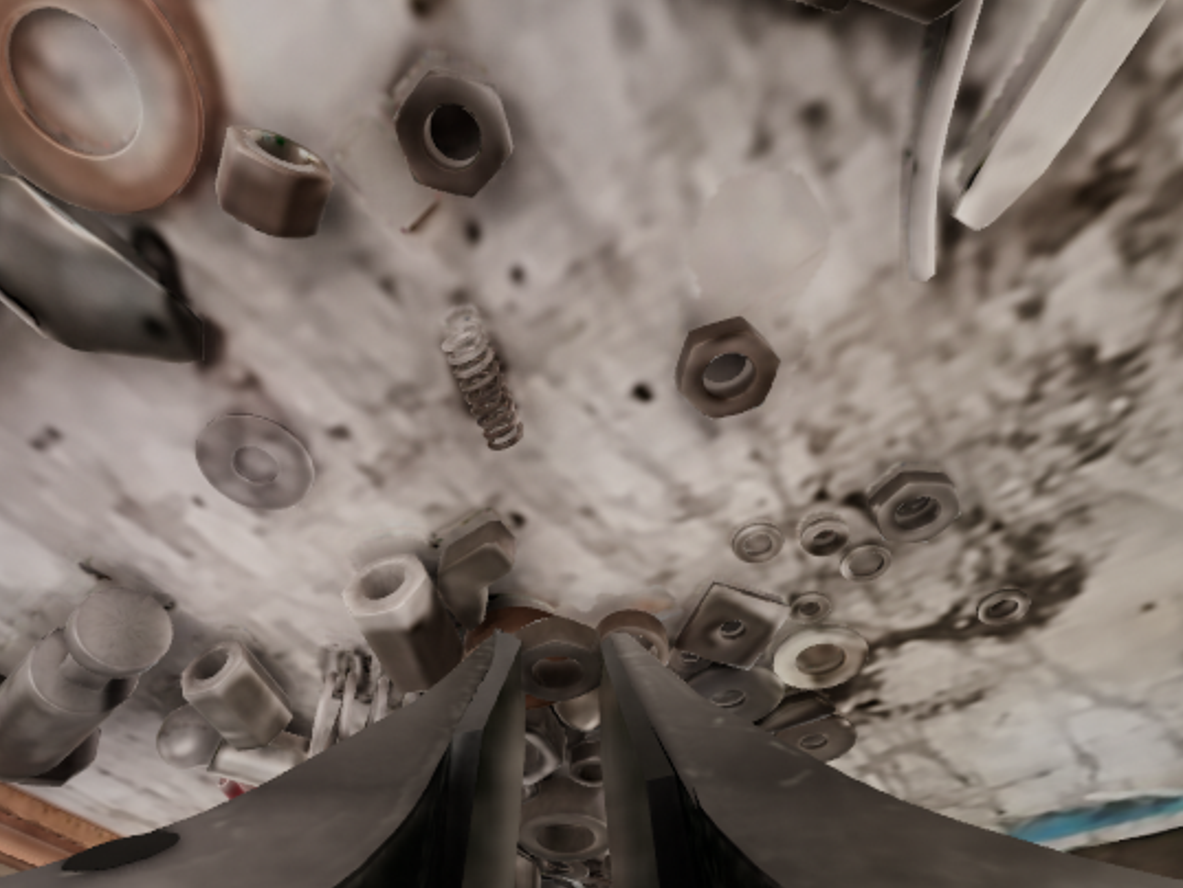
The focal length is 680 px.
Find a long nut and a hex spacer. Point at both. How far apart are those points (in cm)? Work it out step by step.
Long nut: pixel (218, 684), depth ≈ 13.9 cm
Hex spacer: pixel (421, 647), depth ≈ 12.7 cm
Gap in the image plane ≈ 4.5 cm
Depth gap = 13.9 - 12.7 = 1.2 cm
Distance = √(gap in the image plane² + depth gap²) = √(4.5² + 1.2²) = 4.7 cm
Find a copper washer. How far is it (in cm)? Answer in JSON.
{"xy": [157, 58], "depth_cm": 8.3}
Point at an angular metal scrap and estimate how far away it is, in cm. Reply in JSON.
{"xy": [64, 264], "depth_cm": 9.8}
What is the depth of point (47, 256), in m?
0.098
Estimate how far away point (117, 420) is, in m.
0.117
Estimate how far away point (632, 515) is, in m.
0.128
